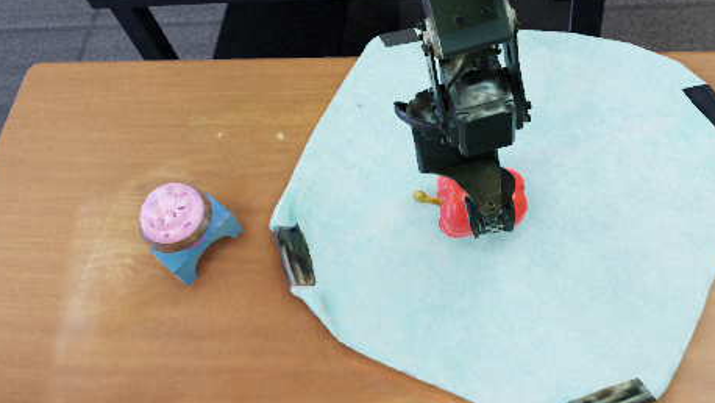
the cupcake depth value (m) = 0.51
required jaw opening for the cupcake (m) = 0.05
